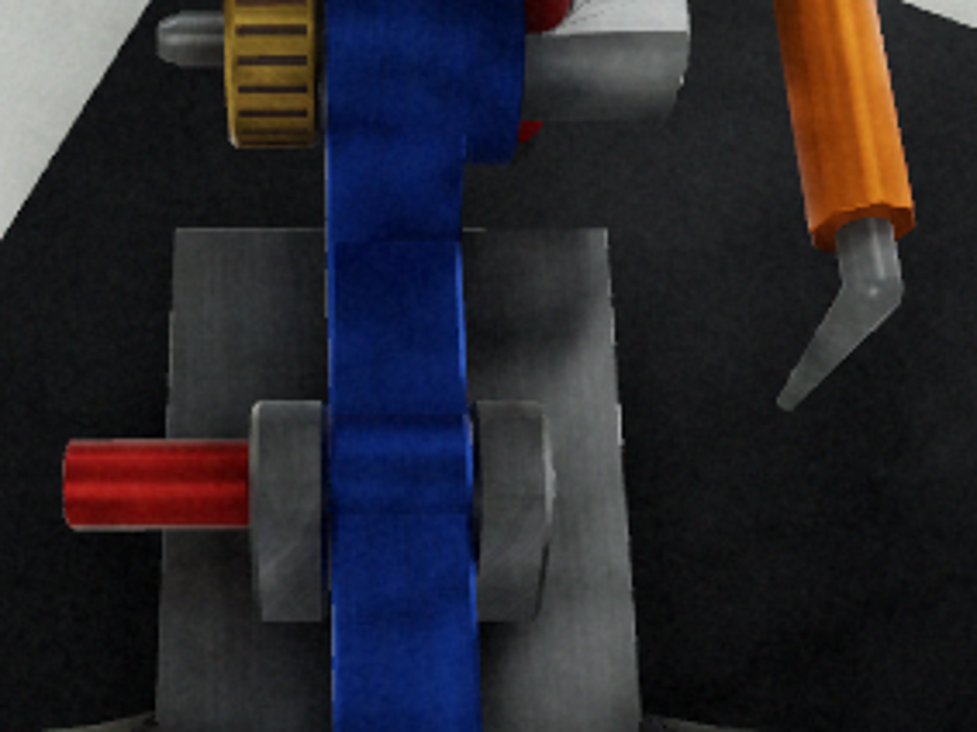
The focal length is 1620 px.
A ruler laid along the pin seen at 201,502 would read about 2.4 centimeters.
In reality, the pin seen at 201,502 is 1.2 centimeters wide.
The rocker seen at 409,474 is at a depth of 20.4 centimeters.
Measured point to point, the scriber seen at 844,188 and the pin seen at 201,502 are 9.4 centimeters apart.
